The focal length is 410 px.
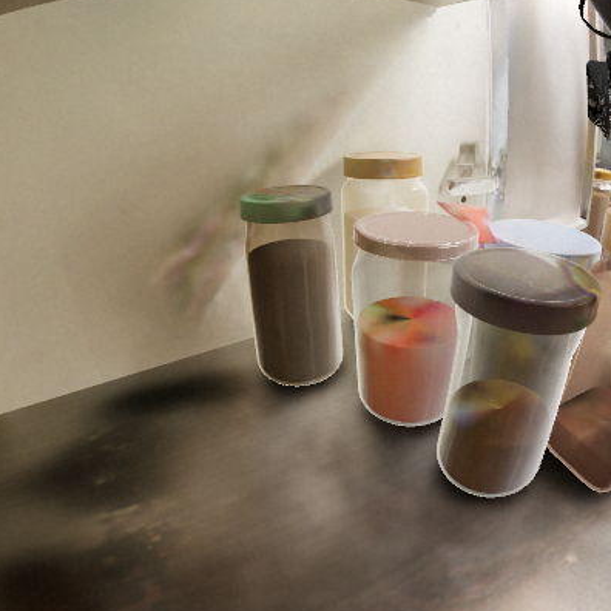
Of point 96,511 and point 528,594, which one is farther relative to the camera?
point 96,511

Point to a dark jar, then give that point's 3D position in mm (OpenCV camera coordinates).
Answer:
(293, 327), at (-7, 14, 258)

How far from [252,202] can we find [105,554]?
0.686 feet

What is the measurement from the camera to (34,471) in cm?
21.2

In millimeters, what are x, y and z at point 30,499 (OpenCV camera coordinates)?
(-172, 116, 191)

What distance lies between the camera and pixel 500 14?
0.328 metres

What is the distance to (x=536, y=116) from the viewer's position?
1.483 feet

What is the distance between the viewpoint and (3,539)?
0.162m

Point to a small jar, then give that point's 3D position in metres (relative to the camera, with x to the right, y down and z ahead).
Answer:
(526, 357), at (0.083, 0.019, 0.137)

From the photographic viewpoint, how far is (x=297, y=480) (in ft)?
0.677

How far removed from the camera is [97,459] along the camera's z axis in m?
0.225

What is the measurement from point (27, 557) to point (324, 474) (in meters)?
0.177

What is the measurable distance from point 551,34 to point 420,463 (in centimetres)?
60.4

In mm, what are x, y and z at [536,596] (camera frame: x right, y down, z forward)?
(97, 127, 124)

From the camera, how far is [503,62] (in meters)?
0.355

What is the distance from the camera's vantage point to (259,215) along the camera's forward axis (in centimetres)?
23.0

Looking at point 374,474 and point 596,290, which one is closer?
point 596,290

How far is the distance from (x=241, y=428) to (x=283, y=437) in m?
0.029

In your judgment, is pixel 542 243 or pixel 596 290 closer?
pixel 596 290
